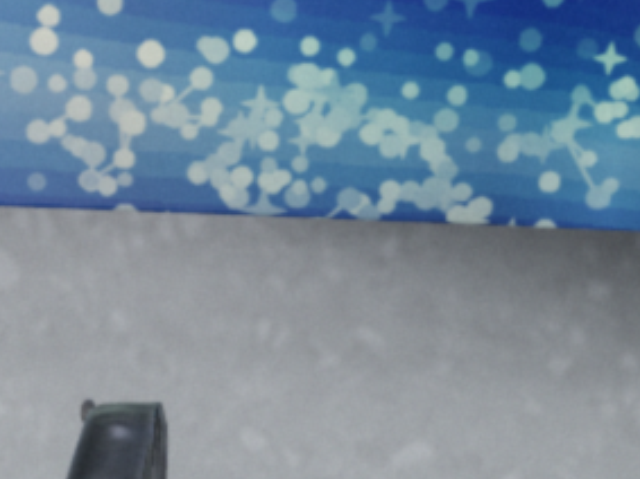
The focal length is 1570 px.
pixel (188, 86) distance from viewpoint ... 18.8 cm.
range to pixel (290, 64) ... 18.8 cm.
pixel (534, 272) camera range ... 23.5 cm.
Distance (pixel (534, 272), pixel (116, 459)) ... 10.8 cm.
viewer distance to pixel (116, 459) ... 14.1 cm.
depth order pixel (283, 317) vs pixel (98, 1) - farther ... Pixel (283, 317).
